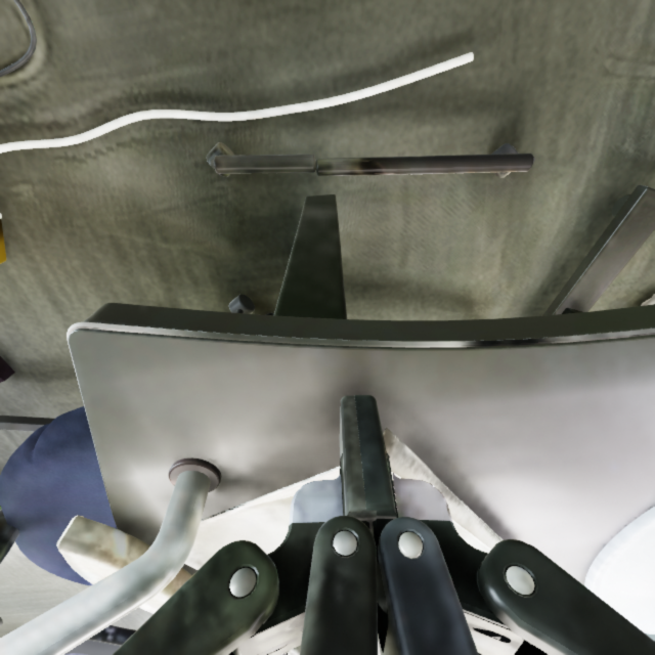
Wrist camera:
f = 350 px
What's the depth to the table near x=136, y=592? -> I'd say 4.0 in.
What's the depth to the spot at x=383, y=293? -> I'd say 33.7 in.
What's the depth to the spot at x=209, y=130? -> I'd say 26.4 in.
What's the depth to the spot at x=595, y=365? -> I'd say 4.1 in.
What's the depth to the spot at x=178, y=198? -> I'd say 28.9 in.
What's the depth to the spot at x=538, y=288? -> I'd say 33.6 in.
